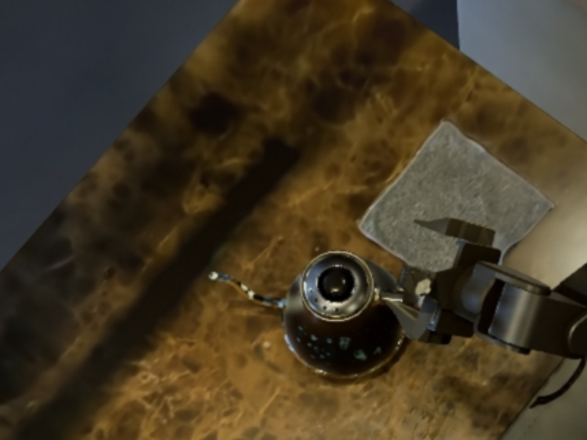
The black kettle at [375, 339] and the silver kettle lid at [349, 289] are 0.09 m apart.
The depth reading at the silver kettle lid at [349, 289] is 2.73 m.
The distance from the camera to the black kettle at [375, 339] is 2.79 m.
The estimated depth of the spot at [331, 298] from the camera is 2.72 m.
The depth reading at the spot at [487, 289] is 2.37 m.
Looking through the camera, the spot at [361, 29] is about 3.01 m away.
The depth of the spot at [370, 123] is 2.97 m.
